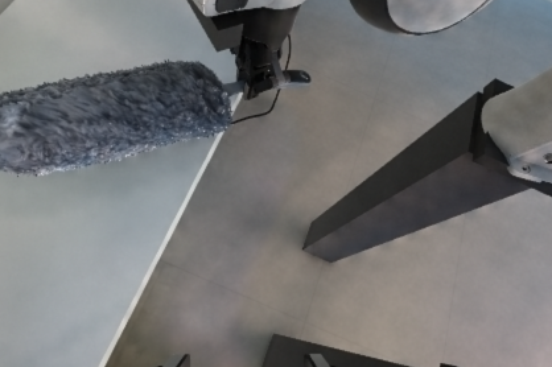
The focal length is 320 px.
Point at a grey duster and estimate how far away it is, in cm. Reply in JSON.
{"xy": [163, 100], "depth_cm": 38.6}
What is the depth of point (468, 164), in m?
0.576
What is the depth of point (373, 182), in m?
0.919
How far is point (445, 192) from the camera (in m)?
0.670
